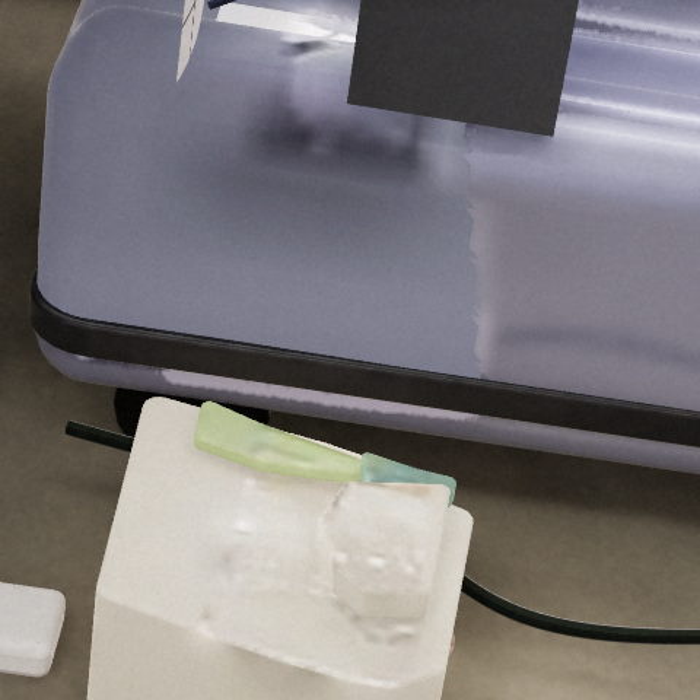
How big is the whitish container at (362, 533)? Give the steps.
Physical span ~ 8.2 cm
Edge pixels: (316, 547), (438, 552)
Span in pixels = sqrt((438 - 316)**2 + (552 - 547)**2) = 122 px
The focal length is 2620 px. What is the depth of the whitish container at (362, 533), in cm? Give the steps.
Depth = focal length * physical span / span in pixels = 2620 * 8.2 / 122 = 176.1 cm
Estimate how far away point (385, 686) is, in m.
1.653
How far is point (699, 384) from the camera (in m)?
1.898
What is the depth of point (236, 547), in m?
1.739
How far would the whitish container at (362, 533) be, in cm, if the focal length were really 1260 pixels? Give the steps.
Depth = focal length * physical span / span in pixels = 1260 * 8.2 / 122 = 84.7 cm
